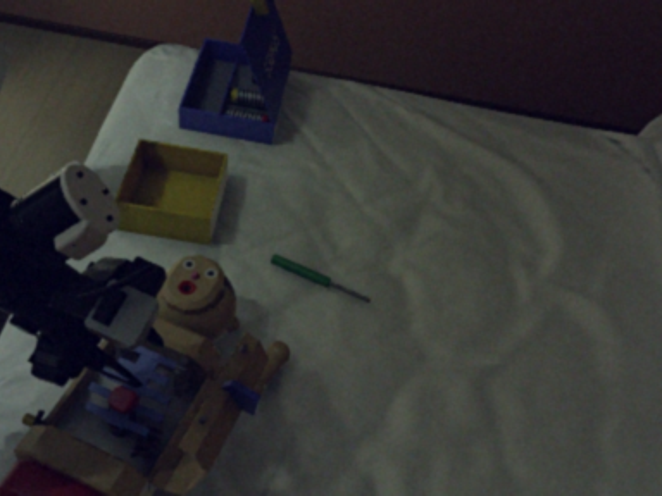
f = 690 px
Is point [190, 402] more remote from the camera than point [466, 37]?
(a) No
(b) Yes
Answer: (a) No
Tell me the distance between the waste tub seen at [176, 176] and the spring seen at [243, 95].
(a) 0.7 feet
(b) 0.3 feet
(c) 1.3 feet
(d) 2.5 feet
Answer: (a) 0.7 feet
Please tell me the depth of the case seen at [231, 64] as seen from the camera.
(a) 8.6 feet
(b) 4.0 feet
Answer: (b) 4.0 feet
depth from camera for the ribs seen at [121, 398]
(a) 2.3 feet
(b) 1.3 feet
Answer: (a) 2.3 feet
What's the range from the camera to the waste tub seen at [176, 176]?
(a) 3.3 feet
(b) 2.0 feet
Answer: (a) 3.3 feet
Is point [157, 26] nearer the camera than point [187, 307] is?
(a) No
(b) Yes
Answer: (a) No
